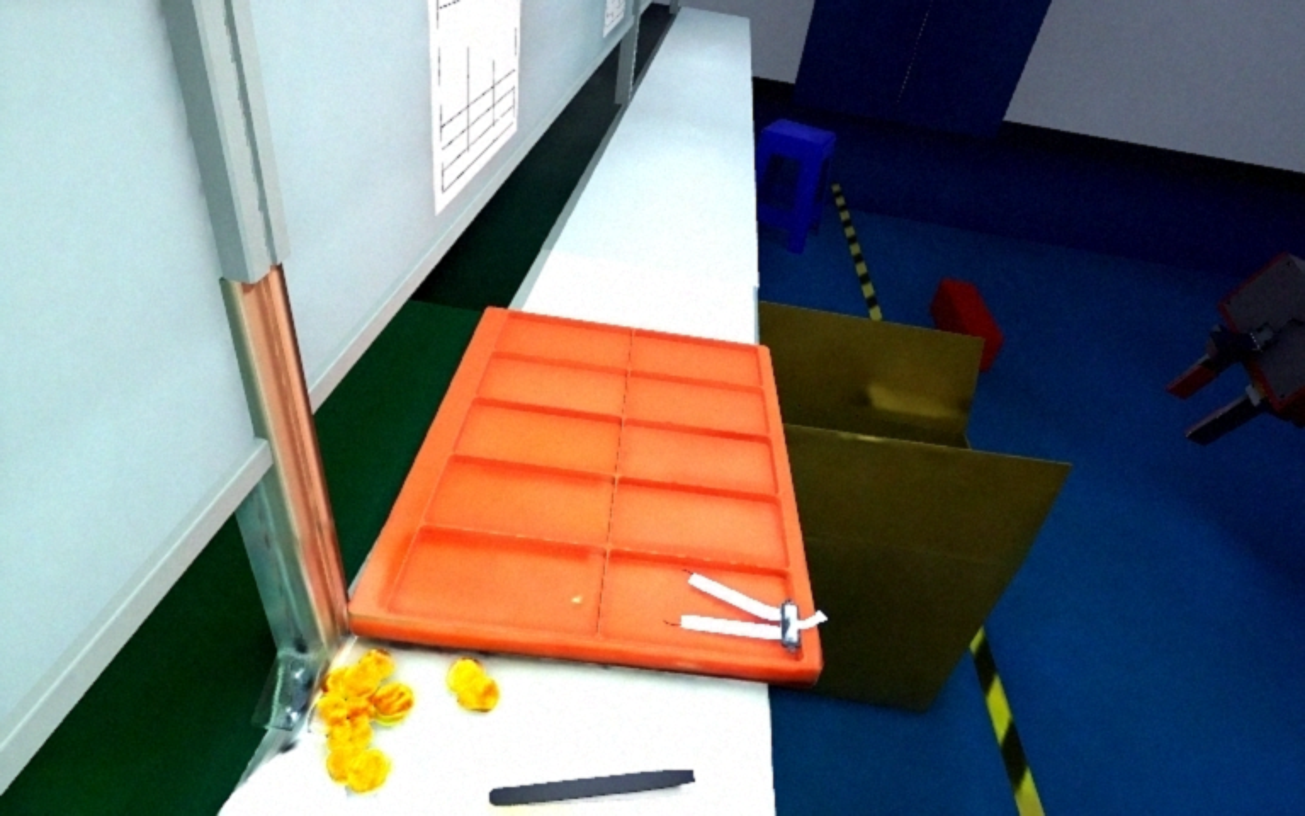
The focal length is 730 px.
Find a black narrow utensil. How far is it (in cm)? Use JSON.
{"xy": [656, 789], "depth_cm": 52.6}
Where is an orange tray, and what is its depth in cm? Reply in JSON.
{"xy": [629, 451], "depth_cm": 79.9}
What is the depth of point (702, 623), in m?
0.62
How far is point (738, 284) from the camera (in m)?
1.22
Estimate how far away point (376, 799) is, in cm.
49.6
